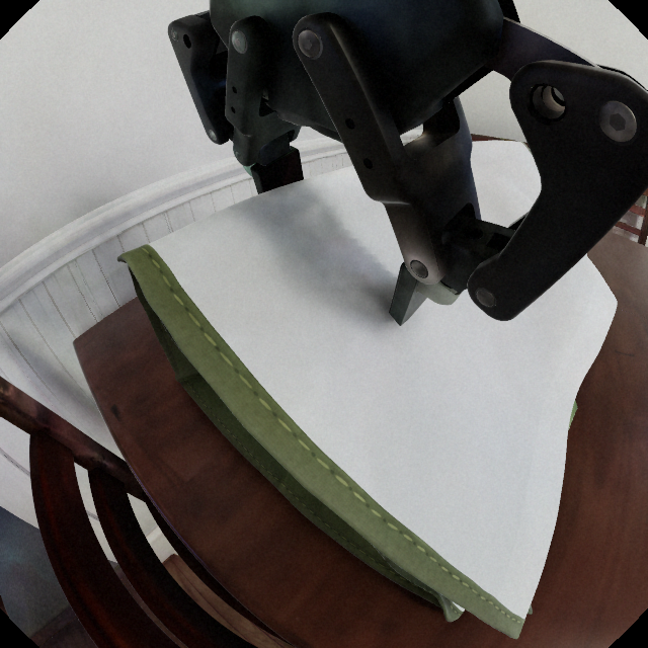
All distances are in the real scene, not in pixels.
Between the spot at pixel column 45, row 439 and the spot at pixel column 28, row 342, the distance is 0.252 m.
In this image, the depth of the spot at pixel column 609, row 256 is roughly 0.415 m.
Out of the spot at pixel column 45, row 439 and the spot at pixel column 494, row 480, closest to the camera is the spot at pixel column 494, row 480.
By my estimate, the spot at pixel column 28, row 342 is 0.311 m from the camera.
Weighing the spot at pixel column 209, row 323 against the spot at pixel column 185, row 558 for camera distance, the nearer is the spot at pixel column 209, row 323.
